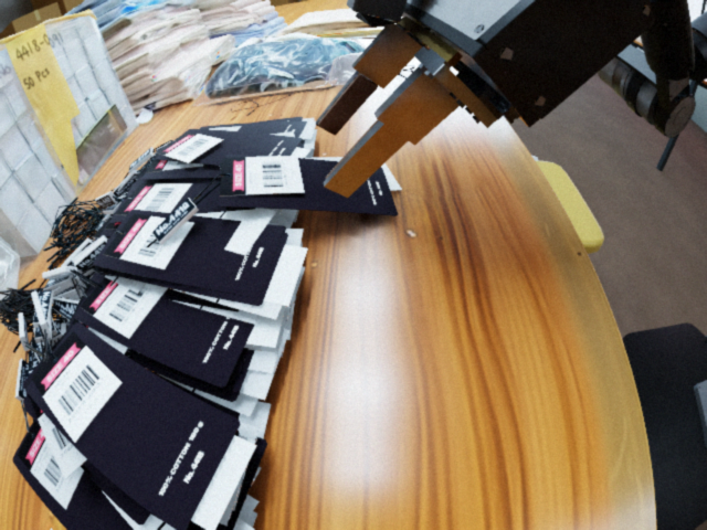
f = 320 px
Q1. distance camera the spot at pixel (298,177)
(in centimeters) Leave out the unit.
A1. 19.2

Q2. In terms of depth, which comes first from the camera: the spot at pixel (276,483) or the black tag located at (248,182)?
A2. spot at pixel (276,483)

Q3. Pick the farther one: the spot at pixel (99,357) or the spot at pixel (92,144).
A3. spot at pixel (92,144)

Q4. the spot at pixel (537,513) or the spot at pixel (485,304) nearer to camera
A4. spot at pixel (537,513)

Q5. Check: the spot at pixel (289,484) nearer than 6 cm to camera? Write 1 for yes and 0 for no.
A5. 0

